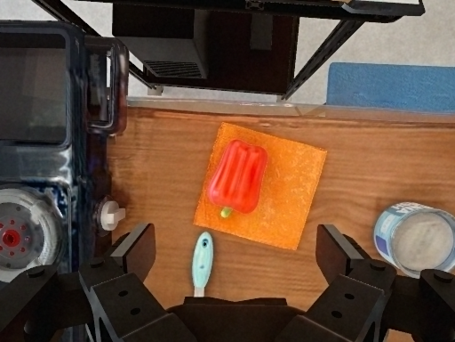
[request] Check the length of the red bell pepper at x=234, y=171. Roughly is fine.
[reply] It comes to about 7 centimetres.
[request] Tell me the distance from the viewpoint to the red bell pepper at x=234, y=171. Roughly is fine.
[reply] 23 centimetres from the camera.
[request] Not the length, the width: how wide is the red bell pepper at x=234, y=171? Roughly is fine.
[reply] The red bell pepper at x=234, y=171: about 4 centimetres.
